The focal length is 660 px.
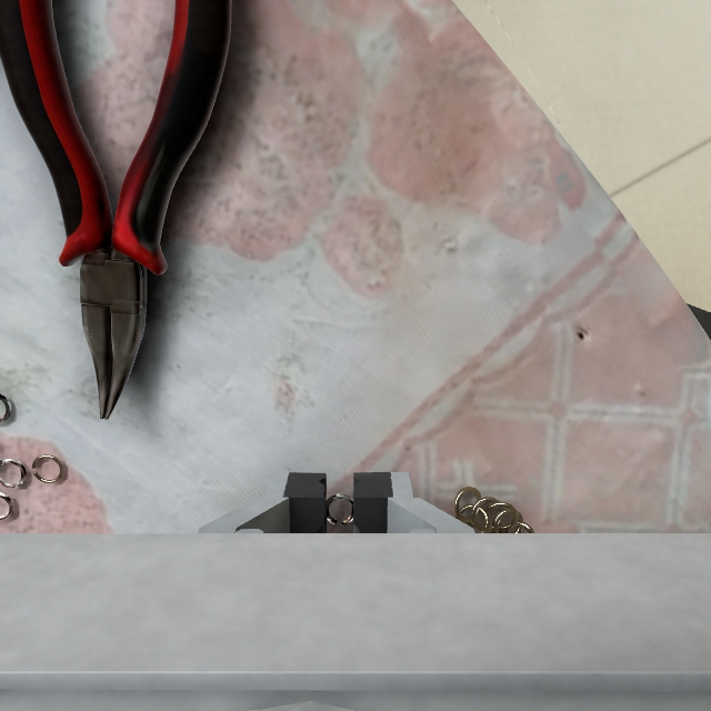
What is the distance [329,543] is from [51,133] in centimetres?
11.2

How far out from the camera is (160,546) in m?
0.116

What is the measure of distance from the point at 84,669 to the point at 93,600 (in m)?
0.015

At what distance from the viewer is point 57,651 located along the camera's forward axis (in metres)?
0.092

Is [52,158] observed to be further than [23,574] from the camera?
Yes

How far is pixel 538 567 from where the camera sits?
0.111 m

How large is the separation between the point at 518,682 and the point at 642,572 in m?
0.035

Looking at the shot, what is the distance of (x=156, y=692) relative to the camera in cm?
8.8

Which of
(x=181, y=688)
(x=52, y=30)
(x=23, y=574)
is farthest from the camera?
(x=52, y=30)

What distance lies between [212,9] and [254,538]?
0.113 m

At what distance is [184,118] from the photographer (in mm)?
151

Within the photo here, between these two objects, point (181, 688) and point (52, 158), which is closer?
point (181, 688)

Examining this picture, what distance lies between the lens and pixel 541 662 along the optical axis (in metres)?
0.089

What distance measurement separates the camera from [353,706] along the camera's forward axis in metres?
0.085

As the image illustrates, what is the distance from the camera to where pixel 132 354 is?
0.169 meters

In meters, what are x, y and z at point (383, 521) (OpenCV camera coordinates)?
(0.007, 0.040, 0.157)

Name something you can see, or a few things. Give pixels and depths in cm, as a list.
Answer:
- jump ring chain (496, 523): 18.4 cm

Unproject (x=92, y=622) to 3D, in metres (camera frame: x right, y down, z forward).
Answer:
(-0.039, 0.039, 0.097)
